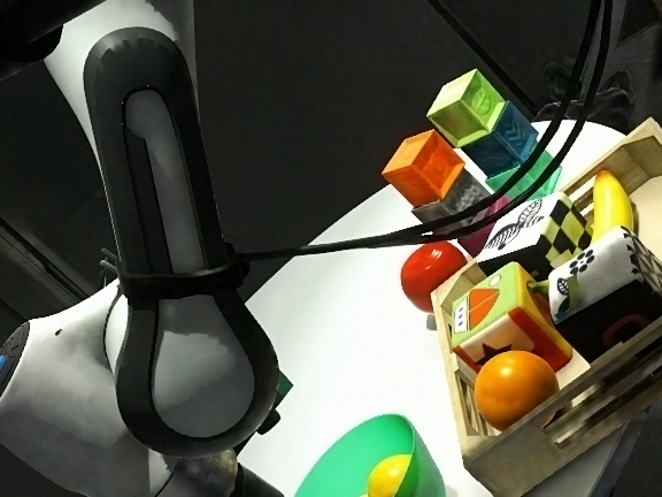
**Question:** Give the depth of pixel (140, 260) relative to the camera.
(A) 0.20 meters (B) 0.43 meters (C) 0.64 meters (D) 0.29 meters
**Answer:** (C)

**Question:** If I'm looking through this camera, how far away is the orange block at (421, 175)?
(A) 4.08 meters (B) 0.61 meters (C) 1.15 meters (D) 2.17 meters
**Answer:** (C)

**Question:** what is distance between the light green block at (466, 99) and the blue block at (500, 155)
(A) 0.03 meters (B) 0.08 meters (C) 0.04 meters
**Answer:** (B)

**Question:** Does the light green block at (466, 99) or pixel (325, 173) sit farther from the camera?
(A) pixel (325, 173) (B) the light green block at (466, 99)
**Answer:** (A)

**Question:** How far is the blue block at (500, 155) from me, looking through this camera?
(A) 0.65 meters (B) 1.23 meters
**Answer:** (B)

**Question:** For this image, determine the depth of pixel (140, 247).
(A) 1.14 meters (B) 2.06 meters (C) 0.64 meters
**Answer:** (C)

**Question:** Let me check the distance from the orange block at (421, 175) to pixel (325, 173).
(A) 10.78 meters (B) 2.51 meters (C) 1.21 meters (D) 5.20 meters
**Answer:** (C)

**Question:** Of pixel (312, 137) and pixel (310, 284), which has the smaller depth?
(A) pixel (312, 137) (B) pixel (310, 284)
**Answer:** (B)

